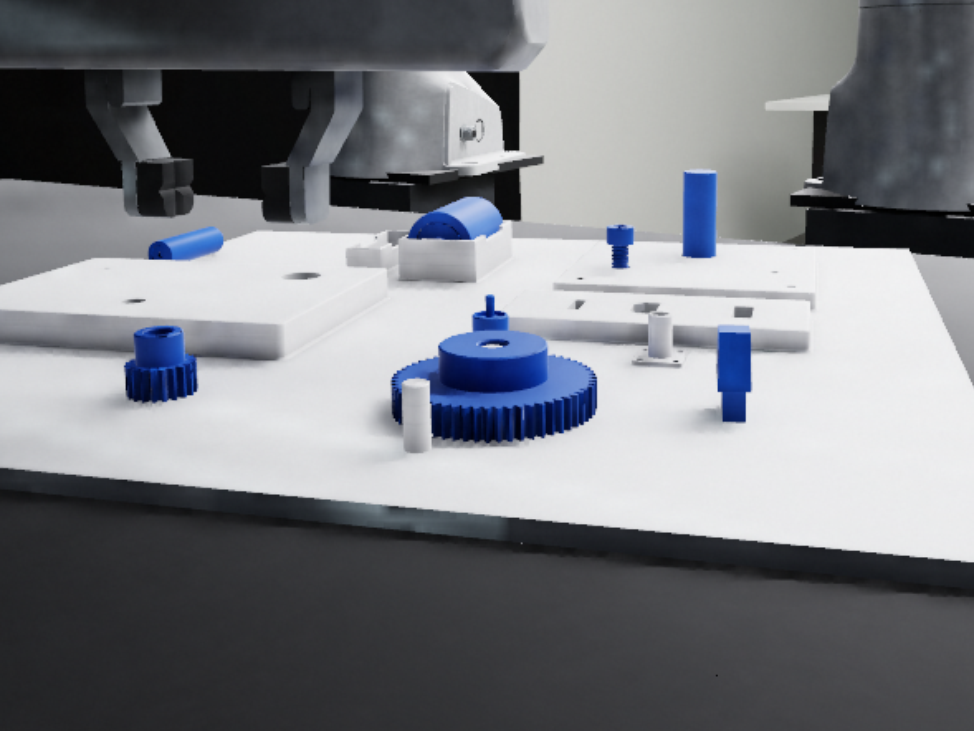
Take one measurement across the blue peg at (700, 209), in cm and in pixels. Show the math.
Real size ≈ 4.2 cm
Opposite edges: (700, 170), (700, 258)
Apparent size = 258 - 170 = 88 px
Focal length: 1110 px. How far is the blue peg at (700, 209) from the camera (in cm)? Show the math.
Depth = focal length * real size / apparent size = 1110 * 4.2 / 88 = 53.0 cm
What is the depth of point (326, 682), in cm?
20.4
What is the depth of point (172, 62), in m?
0.329
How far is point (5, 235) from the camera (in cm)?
73.4
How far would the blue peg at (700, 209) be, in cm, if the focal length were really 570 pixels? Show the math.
Depth = focal length * real size / apparent size = 570 * 4.2 / 88 = 27.2 cm
